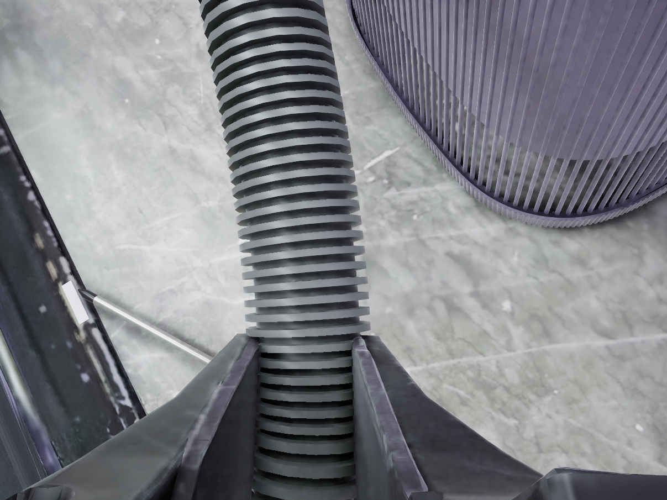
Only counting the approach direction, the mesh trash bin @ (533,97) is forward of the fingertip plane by 13.7 centimetres.
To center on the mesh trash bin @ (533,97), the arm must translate right.
